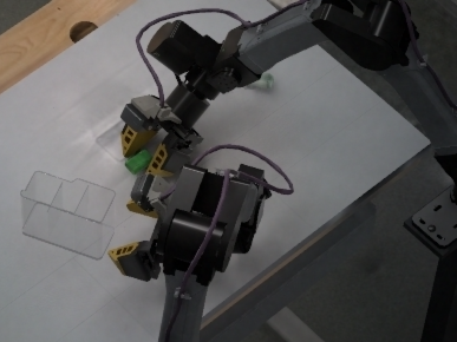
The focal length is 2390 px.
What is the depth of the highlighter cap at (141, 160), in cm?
371.8
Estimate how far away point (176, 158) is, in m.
3.55
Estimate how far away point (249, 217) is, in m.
3.28
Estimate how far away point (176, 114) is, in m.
3.54
